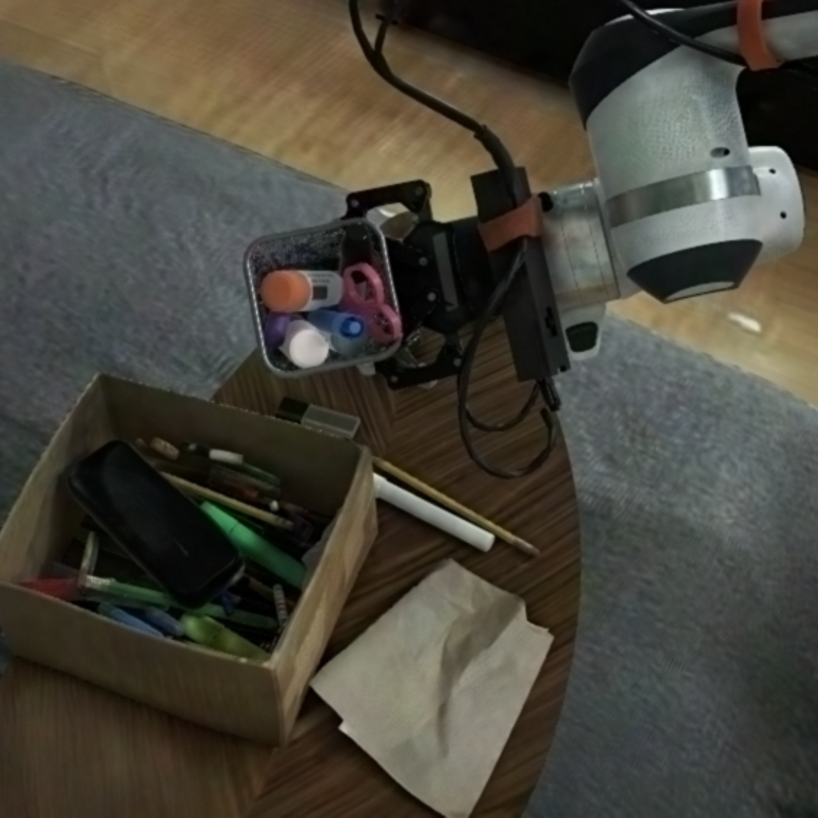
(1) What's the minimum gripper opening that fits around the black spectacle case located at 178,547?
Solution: approx. 61 mm
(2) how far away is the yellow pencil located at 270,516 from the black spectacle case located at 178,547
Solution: approx. 86 mm
